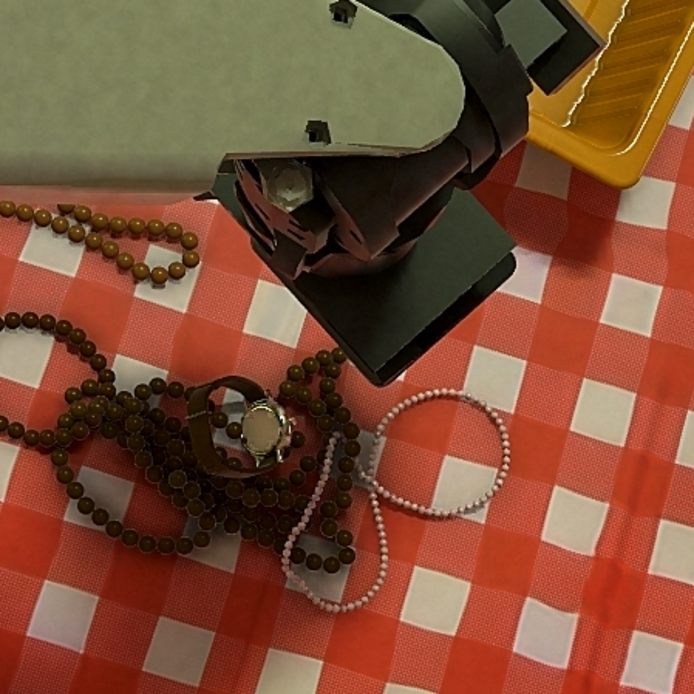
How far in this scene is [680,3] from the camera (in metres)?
0.825

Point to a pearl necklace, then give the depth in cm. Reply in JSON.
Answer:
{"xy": [285, 569], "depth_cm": 78.3}

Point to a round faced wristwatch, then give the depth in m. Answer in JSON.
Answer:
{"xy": [275, 432], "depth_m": 0.793}

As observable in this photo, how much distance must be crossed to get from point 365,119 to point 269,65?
0.088 ft

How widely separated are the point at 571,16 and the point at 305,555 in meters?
0.290

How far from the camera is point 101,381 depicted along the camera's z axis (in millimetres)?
796

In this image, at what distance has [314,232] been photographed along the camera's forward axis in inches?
19.01

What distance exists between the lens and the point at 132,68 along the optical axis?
0.436 metres

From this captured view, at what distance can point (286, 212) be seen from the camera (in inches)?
18.12

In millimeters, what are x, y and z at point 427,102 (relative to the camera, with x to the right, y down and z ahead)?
(20, -60, 450)

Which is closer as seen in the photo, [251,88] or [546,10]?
[251,88]

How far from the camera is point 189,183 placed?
1.452ft

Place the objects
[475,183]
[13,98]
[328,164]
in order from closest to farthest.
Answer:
[13,98] → [328,164] → [475,183]

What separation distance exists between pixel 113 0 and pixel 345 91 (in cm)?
6.0

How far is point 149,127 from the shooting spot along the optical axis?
437mm

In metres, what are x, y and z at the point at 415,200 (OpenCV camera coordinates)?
(0.018, -0.039, 0.483)

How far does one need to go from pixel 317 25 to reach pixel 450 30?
0.127 ft

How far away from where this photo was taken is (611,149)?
31.39 inches

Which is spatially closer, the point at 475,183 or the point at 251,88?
the point at 251,88

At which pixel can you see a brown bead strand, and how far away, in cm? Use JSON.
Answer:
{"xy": [161, 272], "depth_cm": 80.6}
